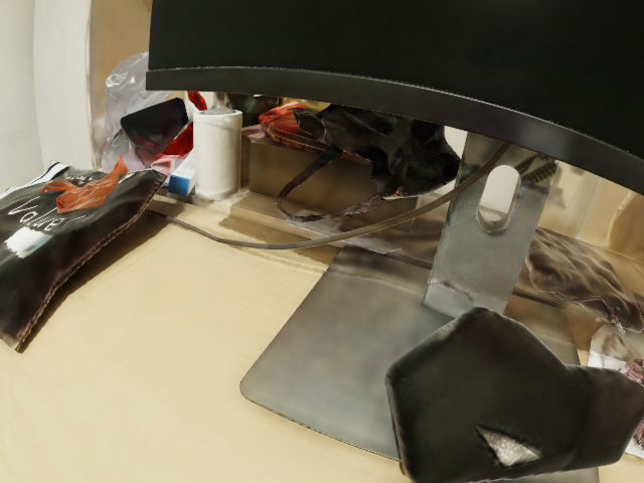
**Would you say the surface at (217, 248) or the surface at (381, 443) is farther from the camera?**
The surface at (217, 248)

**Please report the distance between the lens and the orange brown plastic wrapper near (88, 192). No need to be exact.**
Roughly 14 in

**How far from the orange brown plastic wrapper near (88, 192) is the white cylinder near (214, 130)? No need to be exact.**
Roughly 8 in

